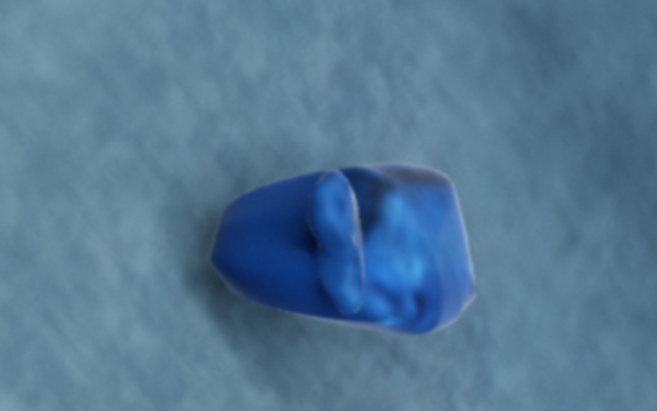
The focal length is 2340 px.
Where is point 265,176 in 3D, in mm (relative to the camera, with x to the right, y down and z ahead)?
(-20, -9, 724)

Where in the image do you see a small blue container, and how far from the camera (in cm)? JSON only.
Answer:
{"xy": [288, 243], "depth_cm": 65.3}

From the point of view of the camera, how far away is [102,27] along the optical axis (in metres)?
0.69

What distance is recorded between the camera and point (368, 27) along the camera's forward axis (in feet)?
2.52

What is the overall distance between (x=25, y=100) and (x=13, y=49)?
1.5 cm

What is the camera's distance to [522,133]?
81.1 centimetres

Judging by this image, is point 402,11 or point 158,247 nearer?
point 158,247

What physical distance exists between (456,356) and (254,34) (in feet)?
0.42

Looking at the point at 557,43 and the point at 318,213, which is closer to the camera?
the point at 318,213

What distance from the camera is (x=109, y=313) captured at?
26.48 inches

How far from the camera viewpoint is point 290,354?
2.356ft

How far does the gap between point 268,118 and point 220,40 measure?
29 millimetres

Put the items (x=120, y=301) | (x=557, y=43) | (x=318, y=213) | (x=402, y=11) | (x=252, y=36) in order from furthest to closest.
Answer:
1. (x=557, y=43)
2. (x=402, y=11)
3. (x=252, y=36)
4. (x=120, y=301)
5. (x=318, y=213)

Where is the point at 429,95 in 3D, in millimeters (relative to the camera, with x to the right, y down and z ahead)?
(34, -37, 781)

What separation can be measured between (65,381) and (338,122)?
14.2cm

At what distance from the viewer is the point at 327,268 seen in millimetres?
639

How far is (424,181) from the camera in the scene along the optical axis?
68.4 cm

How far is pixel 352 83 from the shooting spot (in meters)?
0.76
